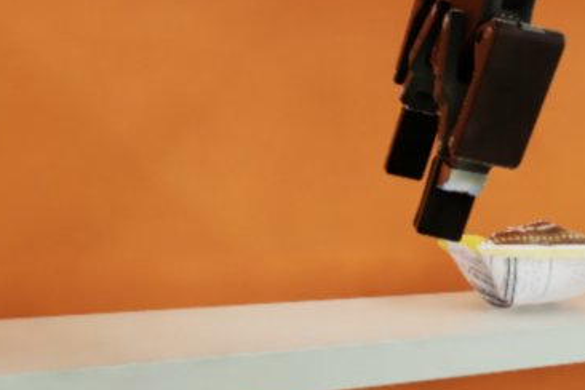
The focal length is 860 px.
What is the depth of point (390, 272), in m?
0.740
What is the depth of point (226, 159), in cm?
66.7
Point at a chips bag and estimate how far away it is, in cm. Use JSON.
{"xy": [525, 264], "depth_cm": 62.5}
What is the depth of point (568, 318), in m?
0.588
